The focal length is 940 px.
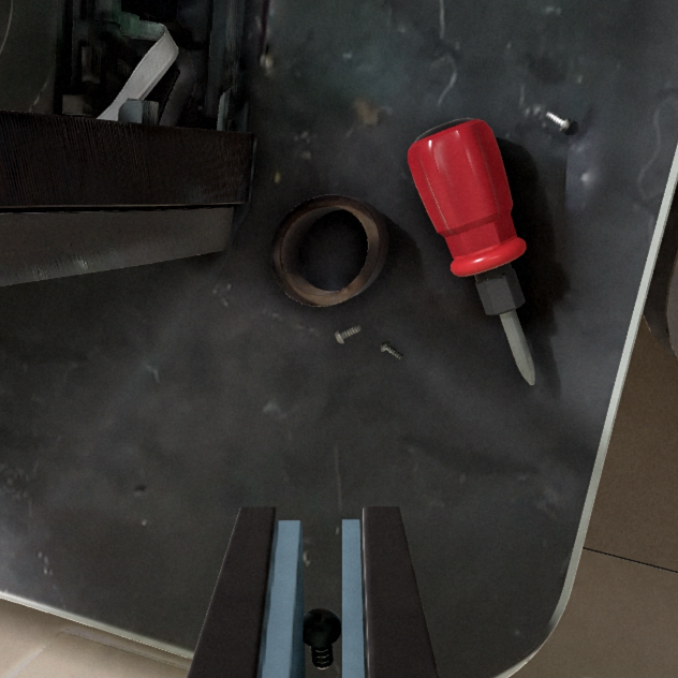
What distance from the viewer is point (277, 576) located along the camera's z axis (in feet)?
0.317

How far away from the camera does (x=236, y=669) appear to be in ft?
0.271

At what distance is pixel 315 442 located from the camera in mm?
362

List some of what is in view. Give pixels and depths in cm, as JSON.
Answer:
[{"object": "small brown tape roll", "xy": [292, 227], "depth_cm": 33.4}, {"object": "screw", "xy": [322, 628], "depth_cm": 10.8}, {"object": "red handled screwdriver", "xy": [474, 219], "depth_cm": 31.2}]

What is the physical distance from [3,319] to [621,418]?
32.69 inches

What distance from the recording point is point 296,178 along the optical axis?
348 millimetres

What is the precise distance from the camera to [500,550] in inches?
13.94

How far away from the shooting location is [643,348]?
105.0 centimetres

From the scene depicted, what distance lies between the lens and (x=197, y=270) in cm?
36.1

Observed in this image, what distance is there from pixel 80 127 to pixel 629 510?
0.979m

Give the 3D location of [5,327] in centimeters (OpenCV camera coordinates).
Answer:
(-13.5, -0.5, 38.1)

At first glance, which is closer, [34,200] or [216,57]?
[34,200]

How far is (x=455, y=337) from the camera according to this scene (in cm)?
34.5

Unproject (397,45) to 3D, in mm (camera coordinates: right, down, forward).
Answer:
(21, -103, 334)

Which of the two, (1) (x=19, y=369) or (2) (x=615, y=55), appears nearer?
(2) (x=615, y=55)

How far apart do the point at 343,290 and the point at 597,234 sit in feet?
0.298

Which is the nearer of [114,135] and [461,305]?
[114,135]

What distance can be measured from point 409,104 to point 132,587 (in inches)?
8.75
